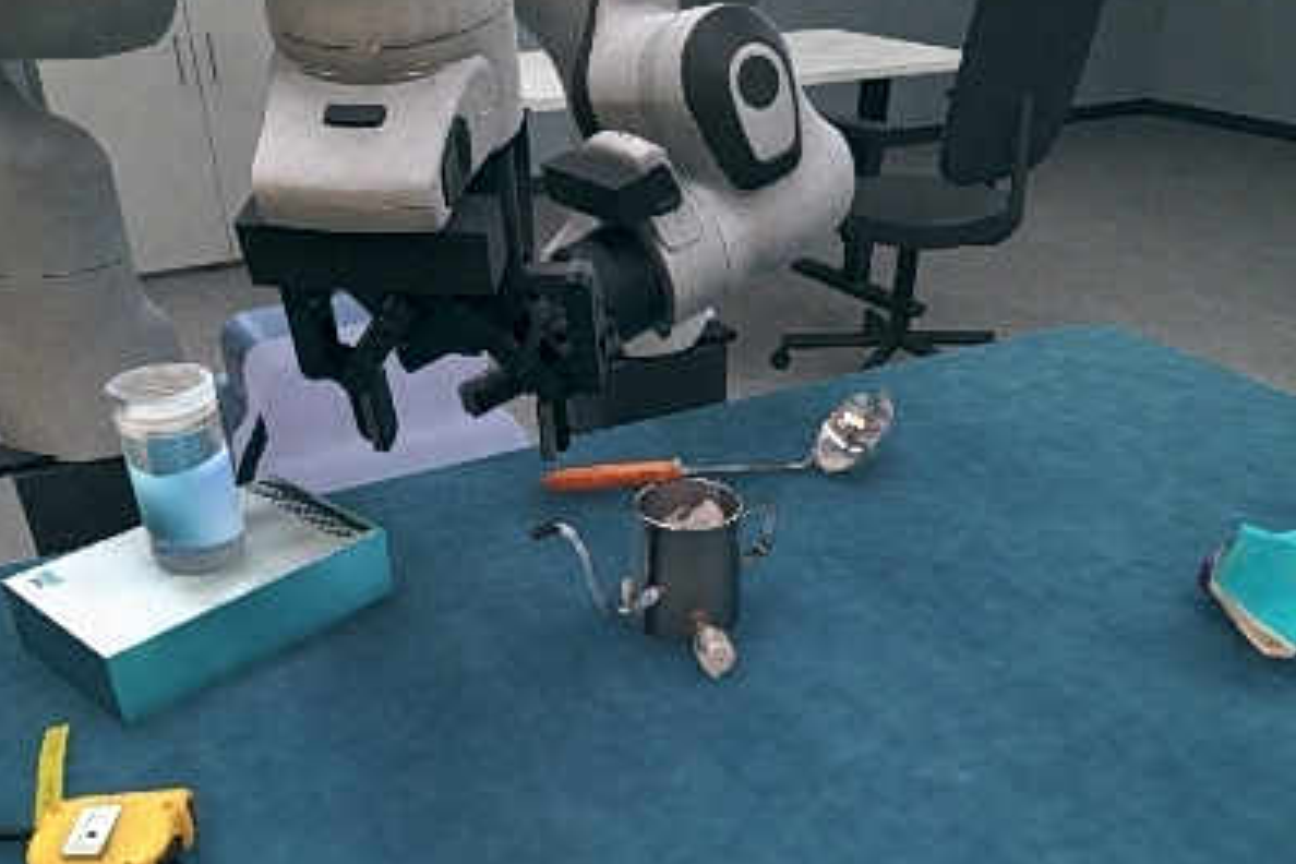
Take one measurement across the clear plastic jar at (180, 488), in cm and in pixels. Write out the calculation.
True span ≈ 5.2 cm
Edges: (137, 499), (232, 476)
Span in pixels = √((232 − 137)² + (499 − 476)²) = 98 px
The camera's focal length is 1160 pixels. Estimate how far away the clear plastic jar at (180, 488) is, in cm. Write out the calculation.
Distance = focal length × true span / span in pixels = 1160 × 5.2 / 98 = 61.6 cm
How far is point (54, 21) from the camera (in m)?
0.767
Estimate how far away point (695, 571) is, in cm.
67.5
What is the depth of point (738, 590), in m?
0.703
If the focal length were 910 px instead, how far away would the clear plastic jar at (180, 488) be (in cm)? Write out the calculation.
Distance = focal length × true span / span in pixels = 910 × 5.2 / 98 = 48.3 cm
